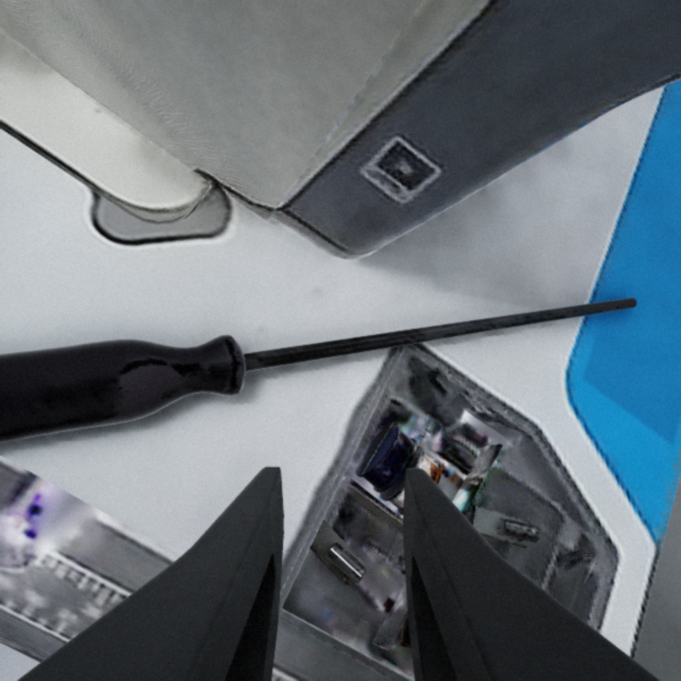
Looking at this wrist-camera photo, should the end effector go up or down to be pointed right at the spot at pixel 411,79?
Answer: Up.
Give me the range from the camera to the spot at pixel 233,97.
Answer: 6.5 in.
Must the end effector translate rightward to align with the dark blue cylinder at 381,471? Answer yes or no.
Answer: Yes.
